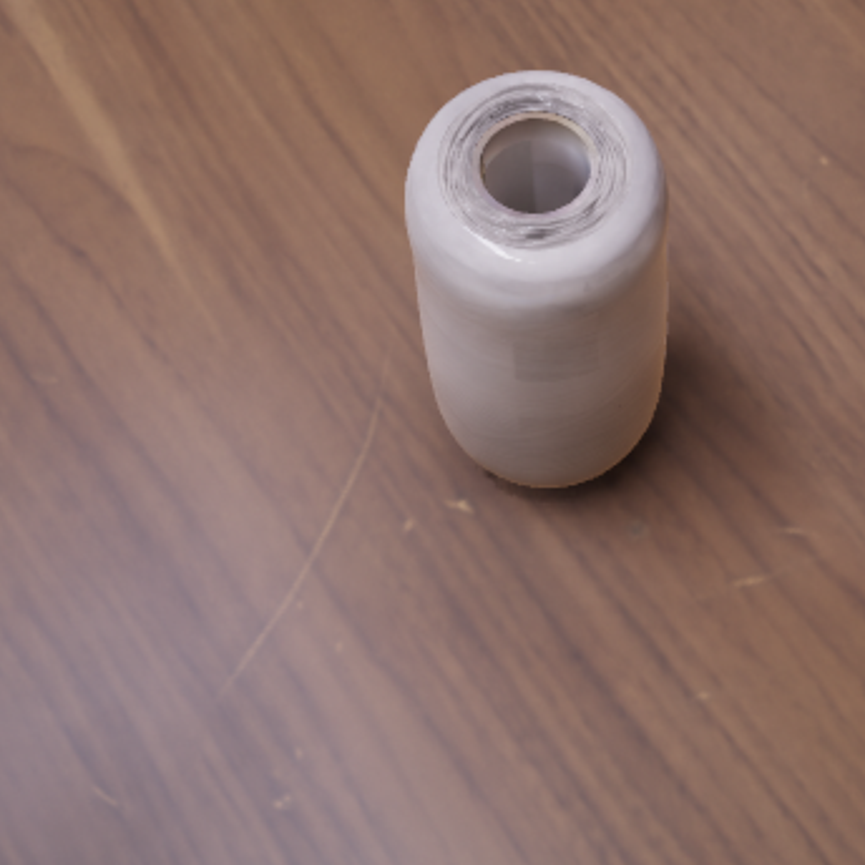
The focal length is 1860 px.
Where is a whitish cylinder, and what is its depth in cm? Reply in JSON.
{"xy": [501, 272], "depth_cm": 32.9}
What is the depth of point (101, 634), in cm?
39.9
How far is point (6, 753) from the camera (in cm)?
38.7
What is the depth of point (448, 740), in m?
0.392
